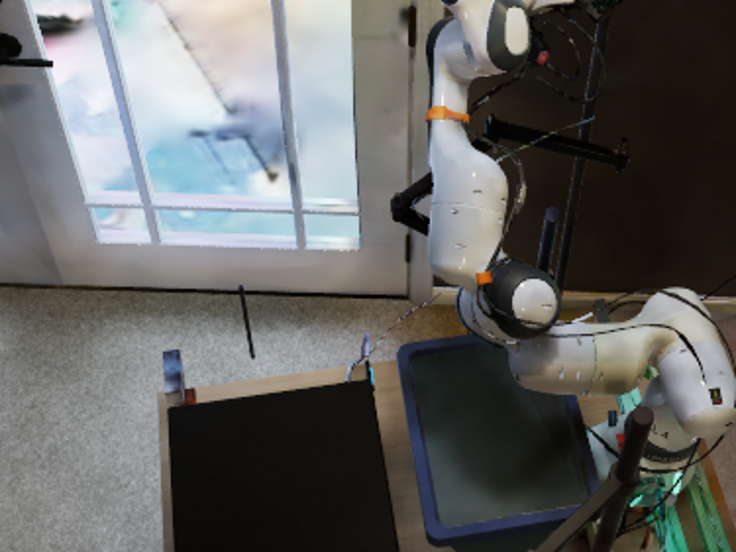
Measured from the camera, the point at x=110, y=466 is 3.05 m away.
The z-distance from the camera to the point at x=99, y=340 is 3.26 m.
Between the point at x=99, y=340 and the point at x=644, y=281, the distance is 1.41 m.
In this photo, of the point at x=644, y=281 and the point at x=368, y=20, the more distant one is the point at x=644, y=281.
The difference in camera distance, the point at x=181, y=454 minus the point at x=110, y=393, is -1.06 m.
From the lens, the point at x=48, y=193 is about 3.02 m away.
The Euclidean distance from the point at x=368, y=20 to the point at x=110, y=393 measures 1.22 m.
